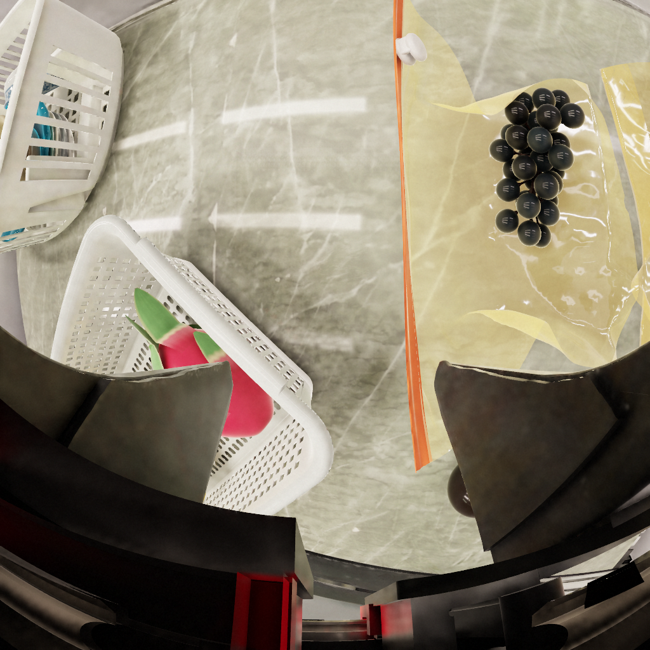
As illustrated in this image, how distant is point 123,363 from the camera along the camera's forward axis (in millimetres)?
367

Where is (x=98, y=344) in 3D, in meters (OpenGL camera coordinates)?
(-0.254, -0.022, -0.308)

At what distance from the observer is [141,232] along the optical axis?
32.4 centimetres

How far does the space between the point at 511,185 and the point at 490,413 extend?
197 mm

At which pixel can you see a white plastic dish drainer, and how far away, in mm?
(63, 190), 268 mm

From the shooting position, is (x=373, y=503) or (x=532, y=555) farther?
(x=373, y=503)

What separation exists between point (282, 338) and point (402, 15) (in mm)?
272

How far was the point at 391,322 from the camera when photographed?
27.6 cm

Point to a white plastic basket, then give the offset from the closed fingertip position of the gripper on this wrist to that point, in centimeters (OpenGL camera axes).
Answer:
[234,337], offset (-5.9, 0.5, -7.6)

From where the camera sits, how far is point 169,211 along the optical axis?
308mm

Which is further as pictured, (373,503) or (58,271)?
(58,271)

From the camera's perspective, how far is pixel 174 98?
0.27 metres

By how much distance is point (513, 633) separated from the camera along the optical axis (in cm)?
2.3

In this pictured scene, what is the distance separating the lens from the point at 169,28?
0.25 metres

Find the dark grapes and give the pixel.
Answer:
[534,136]

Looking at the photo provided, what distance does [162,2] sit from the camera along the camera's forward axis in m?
0.25

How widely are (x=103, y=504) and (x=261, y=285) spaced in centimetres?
29.0

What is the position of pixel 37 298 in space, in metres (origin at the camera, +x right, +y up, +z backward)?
(-0.509, 0.048, -0.424)

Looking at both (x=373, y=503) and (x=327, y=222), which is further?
(x=373, y=503)

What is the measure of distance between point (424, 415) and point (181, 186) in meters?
0.31
